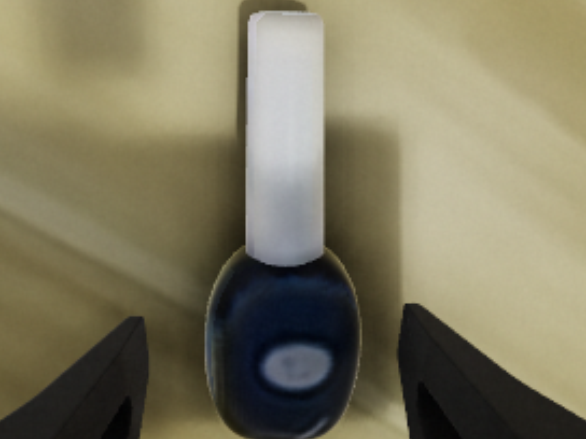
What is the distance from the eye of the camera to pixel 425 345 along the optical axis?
0.317 ft

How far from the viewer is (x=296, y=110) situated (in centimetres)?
10.2

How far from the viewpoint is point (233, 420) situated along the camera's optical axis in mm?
121

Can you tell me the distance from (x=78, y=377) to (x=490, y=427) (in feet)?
0.189

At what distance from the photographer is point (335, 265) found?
4.55 inches

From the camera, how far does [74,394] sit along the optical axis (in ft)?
0.259

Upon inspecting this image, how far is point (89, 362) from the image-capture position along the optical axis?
0.089 meters

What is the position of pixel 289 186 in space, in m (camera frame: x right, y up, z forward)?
(-0.001, 0.007, 0.106)

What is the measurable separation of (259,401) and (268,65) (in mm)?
67

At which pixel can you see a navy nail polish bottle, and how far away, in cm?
(274, 386), 11.6 cm

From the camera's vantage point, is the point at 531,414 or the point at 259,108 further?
the point at 259,108

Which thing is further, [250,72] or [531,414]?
[250,72]

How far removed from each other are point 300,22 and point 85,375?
0.068 meters

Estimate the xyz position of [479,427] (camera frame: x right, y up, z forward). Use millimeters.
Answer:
(24, -27, 76)

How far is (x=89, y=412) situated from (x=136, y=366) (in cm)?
2.5

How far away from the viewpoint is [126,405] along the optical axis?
102 mm

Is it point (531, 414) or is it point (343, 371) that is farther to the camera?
point (343, 371)

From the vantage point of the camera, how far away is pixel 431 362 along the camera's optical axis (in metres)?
0.093
